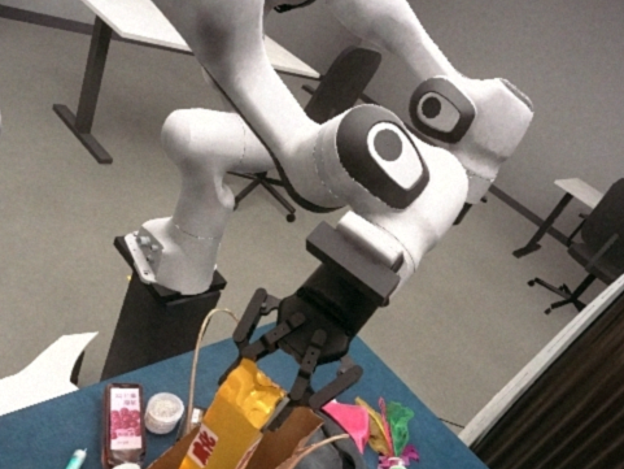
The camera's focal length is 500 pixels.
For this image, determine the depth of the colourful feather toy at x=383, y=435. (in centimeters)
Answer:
Estimated at 96.7 cm.
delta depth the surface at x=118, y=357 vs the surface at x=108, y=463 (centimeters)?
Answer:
Around 51.6 cm deeper.
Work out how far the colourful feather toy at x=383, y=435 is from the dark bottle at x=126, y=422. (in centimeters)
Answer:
Just about 48.2 cm.
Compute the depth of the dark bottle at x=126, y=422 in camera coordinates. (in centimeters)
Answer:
The camera is 75.8 cm from the dark bottle at x=126, y=422.
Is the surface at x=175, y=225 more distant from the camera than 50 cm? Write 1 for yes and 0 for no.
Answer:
1
